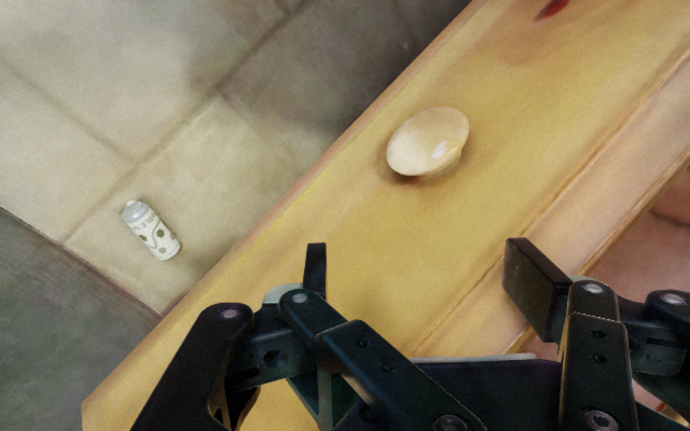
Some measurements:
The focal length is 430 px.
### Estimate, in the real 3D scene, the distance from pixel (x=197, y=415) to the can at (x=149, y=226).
Around 23.4 inches.

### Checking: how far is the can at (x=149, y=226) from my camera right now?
Around 24.3 inches.

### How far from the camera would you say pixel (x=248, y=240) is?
Around 11.3 inches.

